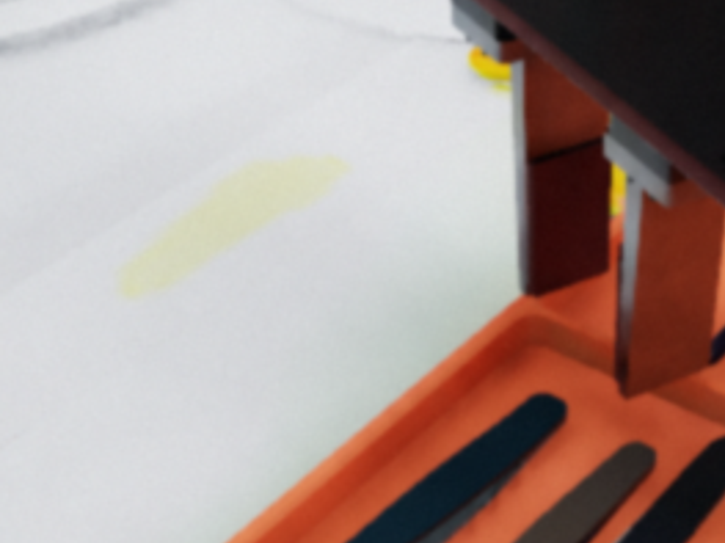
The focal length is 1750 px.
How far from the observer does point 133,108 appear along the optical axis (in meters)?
0.64

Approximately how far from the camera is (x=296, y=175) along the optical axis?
1.954 feet

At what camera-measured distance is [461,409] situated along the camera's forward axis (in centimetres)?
46.2

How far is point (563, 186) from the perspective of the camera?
436 millimetres

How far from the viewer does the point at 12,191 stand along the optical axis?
0.60 metres

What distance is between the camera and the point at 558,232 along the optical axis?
17.46 inches

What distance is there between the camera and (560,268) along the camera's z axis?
0.45 meters

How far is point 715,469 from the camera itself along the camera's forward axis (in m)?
0.43

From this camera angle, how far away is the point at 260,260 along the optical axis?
0.56 meters
